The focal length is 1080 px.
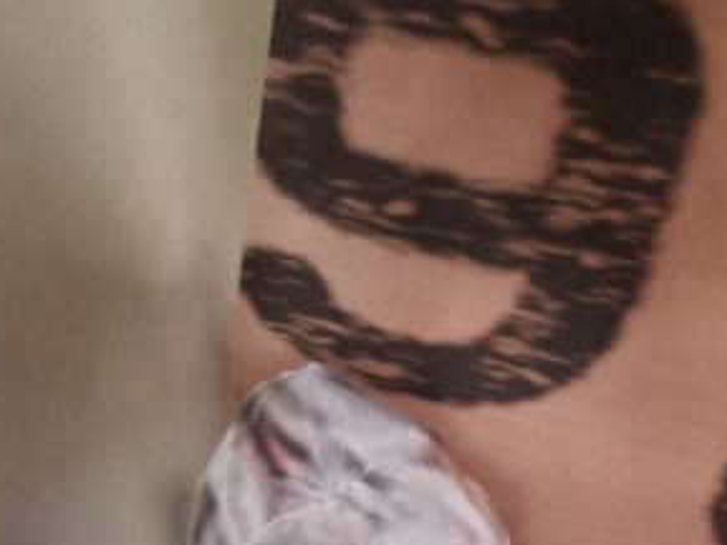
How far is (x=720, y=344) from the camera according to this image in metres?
0.21

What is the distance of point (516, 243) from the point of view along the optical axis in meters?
0.20

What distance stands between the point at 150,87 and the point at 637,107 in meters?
0.09

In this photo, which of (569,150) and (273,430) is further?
(273,430)

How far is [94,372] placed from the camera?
19.5 cm

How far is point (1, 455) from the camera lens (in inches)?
6.60

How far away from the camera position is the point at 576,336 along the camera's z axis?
0.22 metres

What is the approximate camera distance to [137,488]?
0.22 metres

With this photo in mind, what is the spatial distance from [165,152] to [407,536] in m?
0.09

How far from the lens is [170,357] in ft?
0.75

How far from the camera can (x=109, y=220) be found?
192 millimetres

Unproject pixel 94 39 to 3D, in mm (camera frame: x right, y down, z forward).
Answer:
(-44, -38, 178)

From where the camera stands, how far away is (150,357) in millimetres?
218

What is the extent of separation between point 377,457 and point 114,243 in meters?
0.08

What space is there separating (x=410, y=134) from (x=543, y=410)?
7.6cm

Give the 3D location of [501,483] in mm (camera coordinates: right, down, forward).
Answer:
(33, 51, 260)

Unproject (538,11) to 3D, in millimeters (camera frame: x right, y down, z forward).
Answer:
(27, -39, 168)

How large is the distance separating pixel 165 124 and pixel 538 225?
0.241 ft
